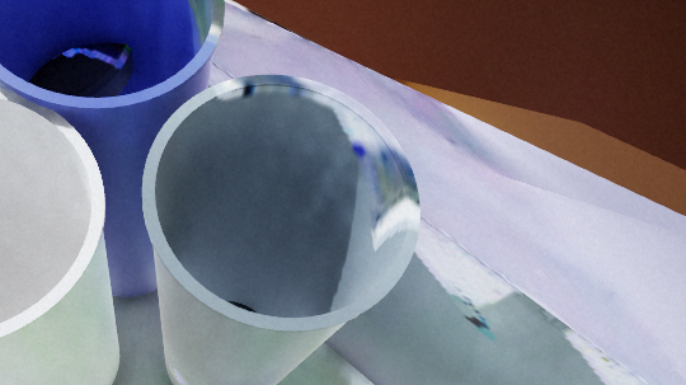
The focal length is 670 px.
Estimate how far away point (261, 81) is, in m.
0.172
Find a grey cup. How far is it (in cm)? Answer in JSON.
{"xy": [272, 272], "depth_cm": 28.3}
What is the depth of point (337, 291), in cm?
22.5
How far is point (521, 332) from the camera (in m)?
0.217
